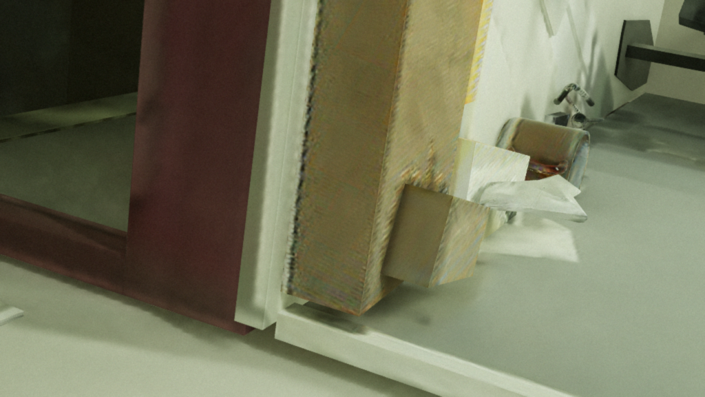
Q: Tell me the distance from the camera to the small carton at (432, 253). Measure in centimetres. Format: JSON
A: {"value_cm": 87.7}
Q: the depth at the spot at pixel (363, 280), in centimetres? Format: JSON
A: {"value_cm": 86.2}
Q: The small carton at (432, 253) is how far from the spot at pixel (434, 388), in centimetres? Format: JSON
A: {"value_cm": 11.5}
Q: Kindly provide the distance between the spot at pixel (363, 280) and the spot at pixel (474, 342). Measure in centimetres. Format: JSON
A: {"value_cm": 12.3}
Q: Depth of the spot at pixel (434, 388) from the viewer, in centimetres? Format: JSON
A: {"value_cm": 85.1}
